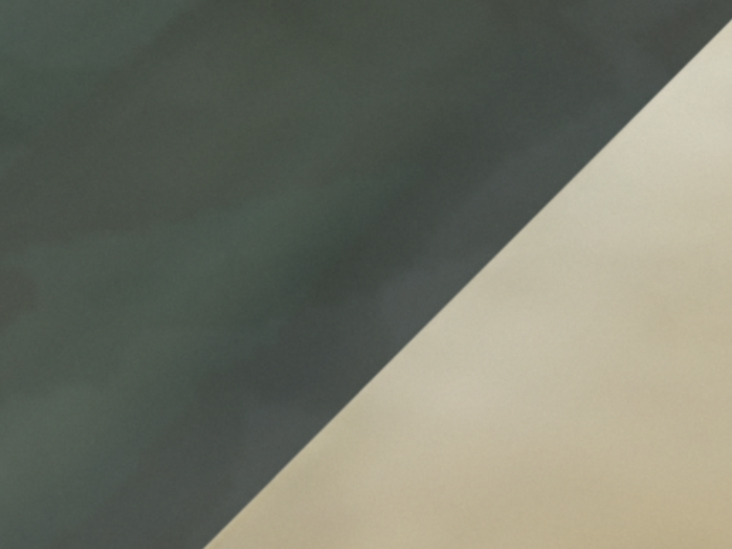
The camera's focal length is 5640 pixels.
Tell me the distance between the camera and point (139, 485).
54.4 centimeters
What is the distance between the camera and point (312, 257)?
56.4 centimeters
How far does point (78, 219) lie from the point of view of this shot?
57.3 centimeters
Say the depth of point (190, 117).
58.2 centimeters
How much more distant than point (532, 240) is point (620, 33)?
17.9 centimeters
